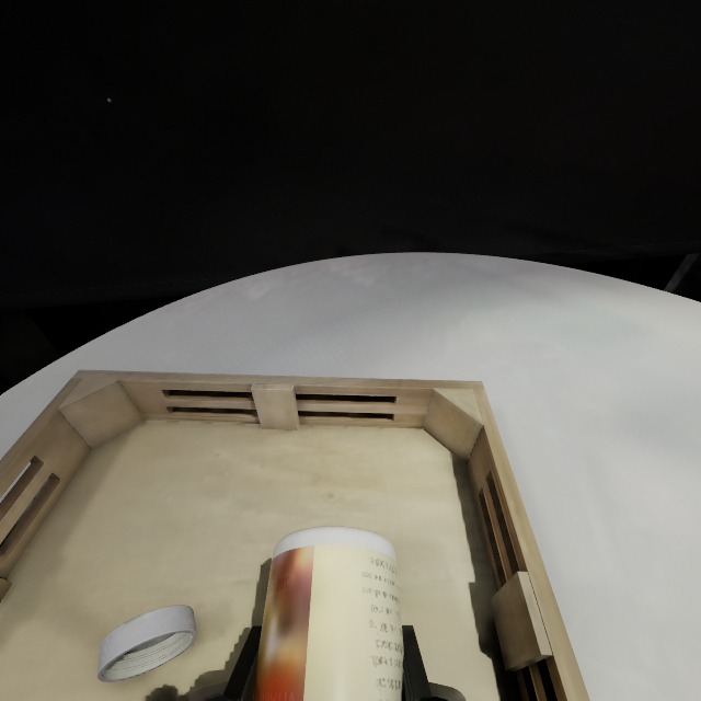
> How much distance separates the camera from pixel (x=365, y=427)?
A) 0.14 m
B) 0.28 m
B
> Tell me the distance between the camera and pixel (x=79, y=651).
A) 0.10 m
B) 0.18 m
C) 0.32 m
B
> Tell me which of pixel (x=295, y=321) and the white cap at (x=147, y=635) sits nearer to the lens.
A) the white cap at (x=147, y=635)
B) pixel (x=295, y=321)
A
> What's the depth of pixel (x=230, y=609) in this frame?
A) 0.19 m
B) 0.05 m
C) 0.09 m
A
> Give an estimate of the distance between pixel (x=230, y=609) and the white cap at (x=147, y=635).
A) 0.07 m
B) 0.05 m
C) 0.02 m
D) 0.03 m
B
> In this picture, how far from the camera is pixel (x=418, y=541)?
A) 0.12 m
B) 0.06 m
C) 0.04 m
D) 0.22 m
D
